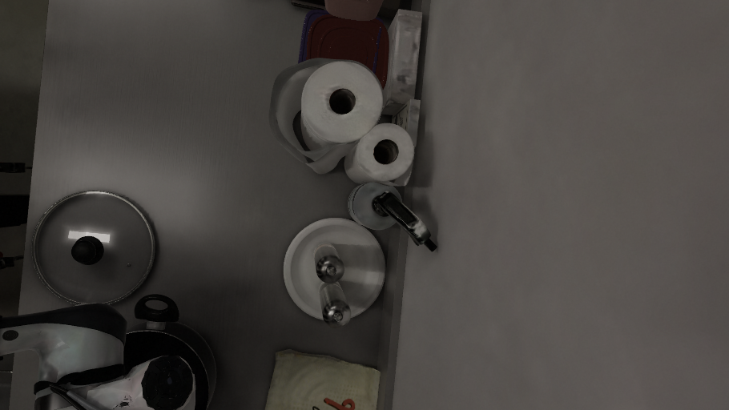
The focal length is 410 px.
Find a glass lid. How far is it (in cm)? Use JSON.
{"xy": [90, 235], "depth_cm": 84.4}
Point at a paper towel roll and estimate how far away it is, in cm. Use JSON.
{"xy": [364, 165], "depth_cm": 65.4}
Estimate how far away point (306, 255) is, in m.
0.918
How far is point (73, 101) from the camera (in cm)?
87.1
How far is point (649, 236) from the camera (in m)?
0.259
